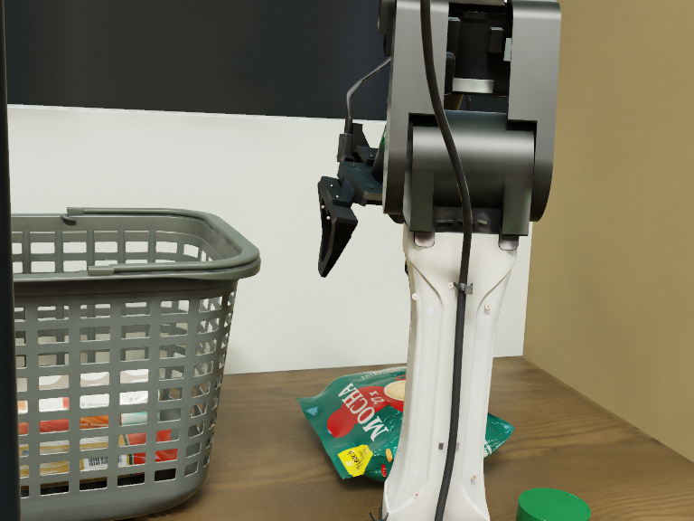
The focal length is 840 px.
<question>Please report the distance between the lens and the dark grey plastic basket located at 154,489. I need it in metres. Return JSON.</question>
<answer>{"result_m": 0.837}</answer>
<question>The spot at pixel 113,437 — depth (metres)? Return JSON.</question>
<answer>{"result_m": 0.802}</answer>
<question>What is the depth value of the spot at pixel 381,341 (metres)? Return JSON.</question>
<answer>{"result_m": 1.348}</answer>
<question>Depth reading at the spot at pixel 518,55 (metres)? Return JSON.</question>
<answer>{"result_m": 0.455}</answer>
<question>Range to the spot at pixel 579,208 (metres)? Return JSON.</question>
<answer>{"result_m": 1.262}</answer>
<question>So how far is the spot at pixel 579,208 from the dark grey plastic basket located at 154,489 (metres)? Return JSON.</question>
<answer>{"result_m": 0.755}</answer>
<question>Tell me the distance between the camera and the spot at pixel 205,175. I need it in metres. Return JSON.</question>
<answer>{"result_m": 1.191}</answer>
